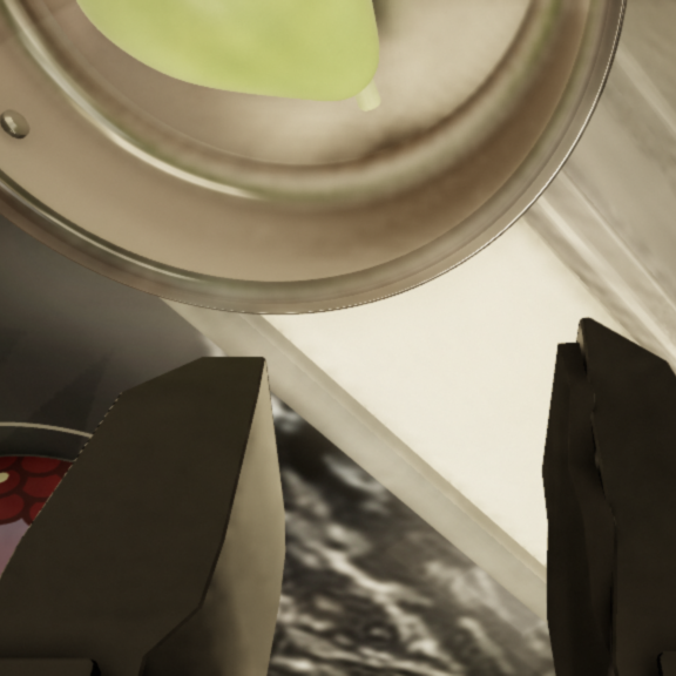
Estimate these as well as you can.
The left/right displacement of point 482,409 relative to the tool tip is 1.1 cm to the right.
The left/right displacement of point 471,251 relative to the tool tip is 0.7 cm to the right.
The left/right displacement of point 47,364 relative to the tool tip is 7.0 cm to the left.
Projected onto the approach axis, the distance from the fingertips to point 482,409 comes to 6.5 cm.
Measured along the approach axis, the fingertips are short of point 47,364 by 6.5 cm.
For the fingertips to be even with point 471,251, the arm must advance 3.7 cm.
